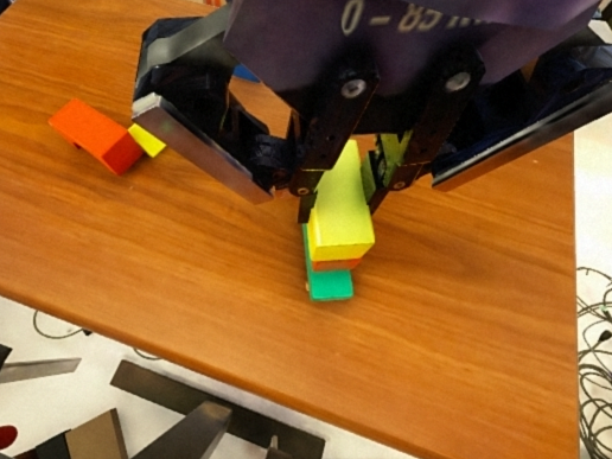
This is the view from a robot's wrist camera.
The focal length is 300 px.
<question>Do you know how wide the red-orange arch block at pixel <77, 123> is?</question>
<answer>3.1 cm</answer>
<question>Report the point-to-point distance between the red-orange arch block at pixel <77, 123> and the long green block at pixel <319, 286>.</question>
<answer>22.4 cm</answer>
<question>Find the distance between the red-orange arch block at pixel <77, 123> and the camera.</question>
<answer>23.2 cm</answer>
